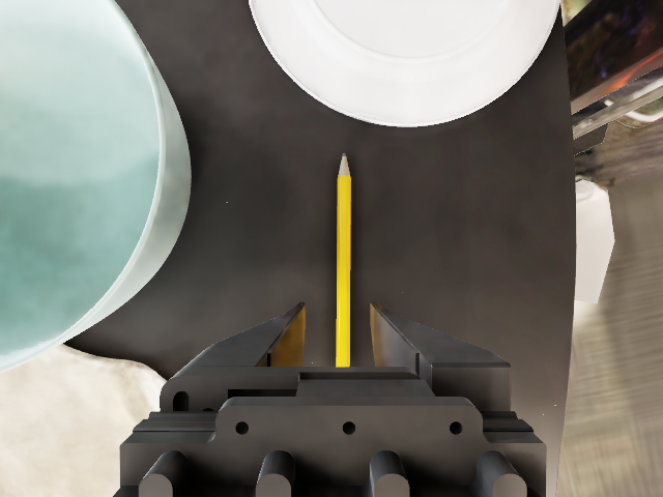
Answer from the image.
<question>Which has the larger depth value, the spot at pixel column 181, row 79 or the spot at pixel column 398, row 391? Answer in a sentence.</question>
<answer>Of the spot at pixel column 181, row 79 and the spot at pixel column 398, row 391, the more distant from the viewpoint is the spot at pixel column 181, row 79.</answer>
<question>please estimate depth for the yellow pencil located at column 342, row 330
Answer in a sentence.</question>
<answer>The estimated depth of the yellow pencil located at column 342, row 330 from the camera is 167 mm.</answer>
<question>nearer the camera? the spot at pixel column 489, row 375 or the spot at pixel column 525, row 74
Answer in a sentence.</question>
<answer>Weighing the spot at pixel column 489, row 375 against the spot at pixel column 525, row 74 for camera distance, the nearer is the spot at pixel column 489, row 375.</answer>
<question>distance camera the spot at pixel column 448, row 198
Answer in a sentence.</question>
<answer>The spot at pixel column 448, row 198 is at a depth of 178 mm.</answer>
